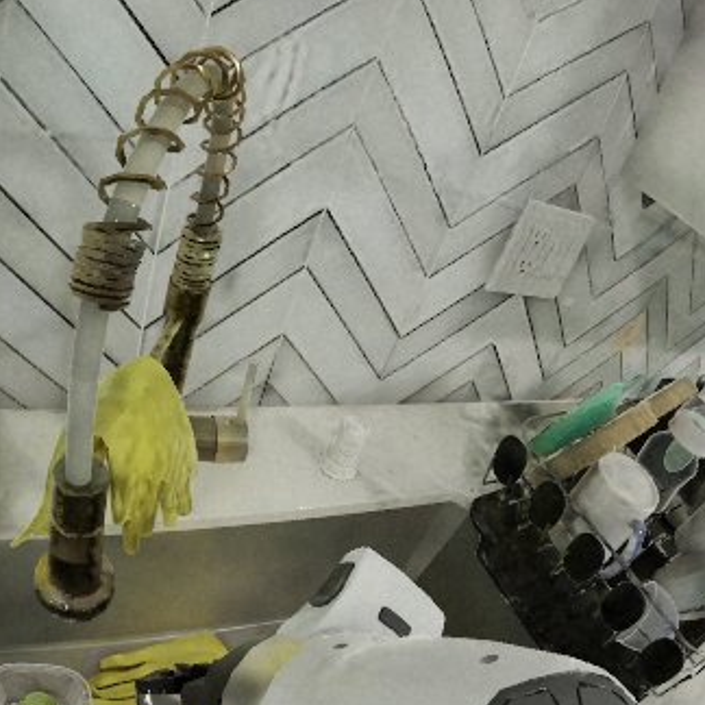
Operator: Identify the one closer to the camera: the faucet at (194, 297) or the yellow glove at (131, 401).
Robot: The yellow glove
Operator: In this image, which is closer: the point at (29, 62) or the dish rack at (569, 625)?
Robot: The point at (29, 62)
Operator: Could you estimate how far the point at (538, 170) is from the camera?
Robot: About 640 mm
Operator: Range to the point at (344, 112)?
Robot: About 511 mm
